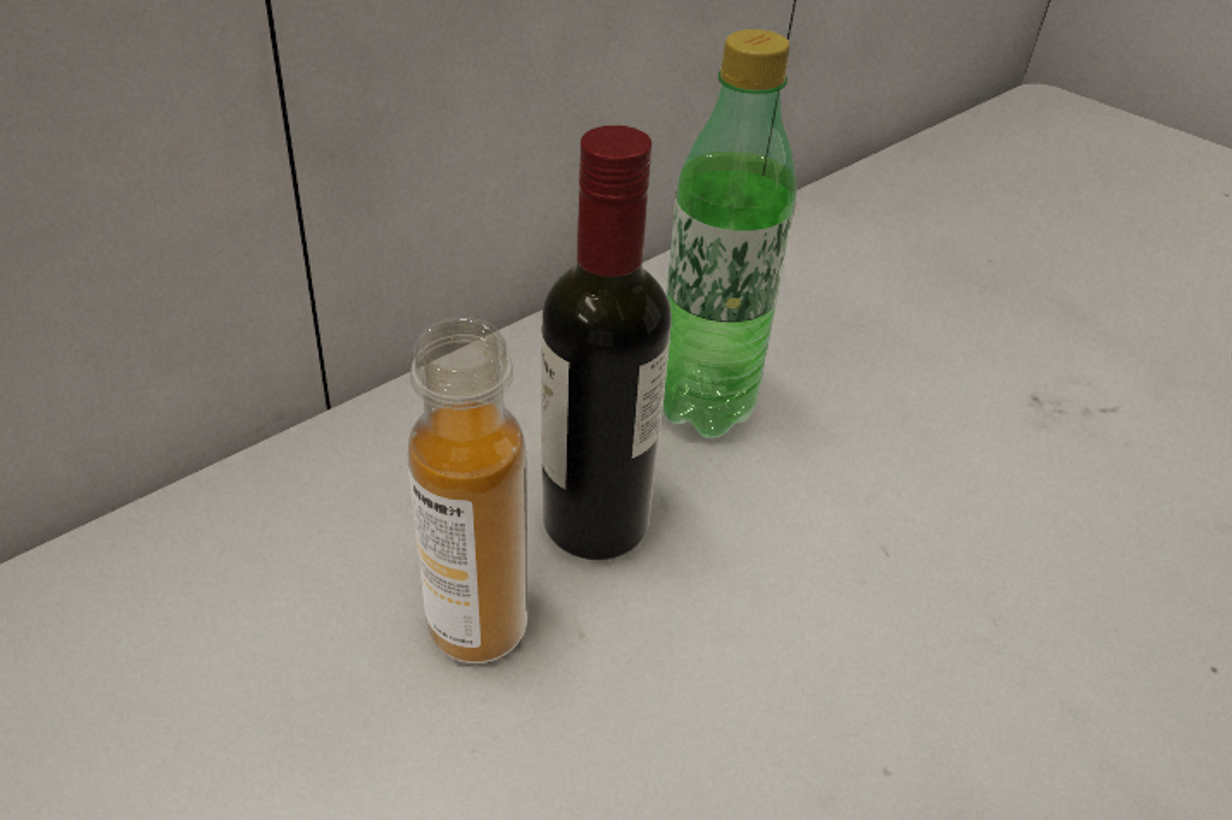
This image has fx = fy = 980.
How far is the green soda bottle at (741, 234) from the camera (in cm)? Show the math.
Real size ≈ 6.0 cm
Edges: (673, 221), (787, 243)
Apparent size = √((787 - 673)² + (243 - 221)²) = 116 px
Depth = focal length × real size / apparent size = 980 × 6.0 / 116 = 50.7 cm
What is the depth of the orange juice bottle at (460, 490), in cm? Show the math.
Real size ≈ 4.9 cm
Edges: (412, 490), (527, 490)
Apparent size = 527 - 412 = 115 px
Depth = focal length × real size / apparent size = 980 × 4.9 / 115 = 41.8 cm
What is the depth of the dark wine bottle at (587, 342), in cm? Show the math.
Real size ≈ 6.0 cm
Edges: (541, 342), (670, 342)
Apparent size = 670 - 541 = 129 px
Depth = focal length × real size / apparent size = 980 × 6.0 / 129 = 45.6 cm
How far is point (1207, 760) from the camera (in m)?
0.437
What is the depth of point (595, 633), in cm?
49.3
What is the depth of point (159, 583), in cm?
52.1
